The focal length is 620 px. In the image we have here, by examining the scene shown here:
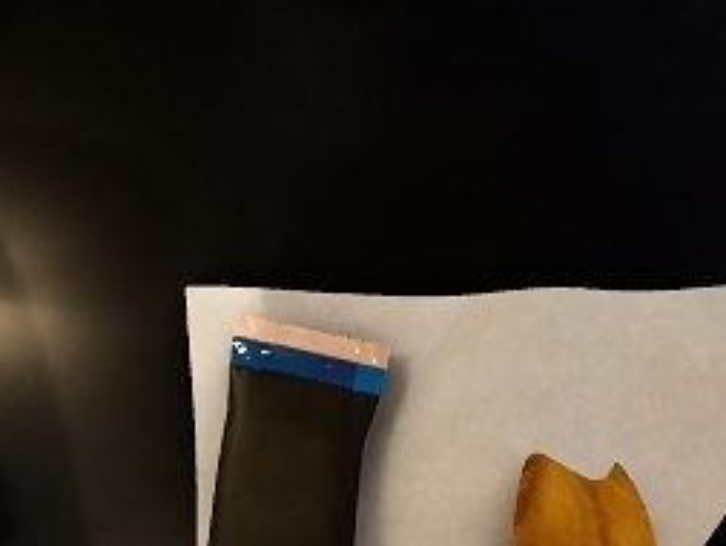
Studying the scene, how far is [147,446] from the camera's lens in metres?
0.184

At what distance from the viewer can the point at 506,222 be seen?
20.7 cm

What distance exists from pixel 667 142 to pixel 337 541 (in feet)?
0.526

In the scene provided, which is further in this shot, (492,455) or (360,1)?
(360,1)

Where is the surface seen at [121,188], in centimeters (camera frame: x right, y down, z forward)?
(-8.2, -2.9, 20.2)

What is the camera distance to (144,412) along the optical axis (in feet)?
0.611

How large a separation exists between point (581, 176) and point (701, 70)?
5.3 cm

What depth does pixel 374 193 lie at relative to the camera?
0.679 ft

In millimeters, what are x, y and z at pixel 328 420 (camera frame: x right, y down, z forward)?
(-11, 42, 173)

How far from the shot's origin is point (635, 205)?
0.211 meters

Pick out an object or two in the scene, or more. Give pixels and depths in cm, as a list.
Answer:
- snack packet (297, 530): 16.6 cm

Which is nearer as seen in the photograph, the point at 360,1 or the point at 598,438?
the point at 598,438

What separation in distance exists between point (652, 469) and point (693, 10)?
14.9 centimetres

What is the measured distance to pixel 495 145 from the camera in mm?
213

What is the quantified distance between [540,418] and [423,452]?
35 mm

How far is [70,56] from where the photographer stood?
0.211m

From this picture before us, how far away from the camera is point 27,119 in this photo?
8.08 inches

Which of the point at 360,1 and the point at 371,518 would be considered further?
the point at 360,1
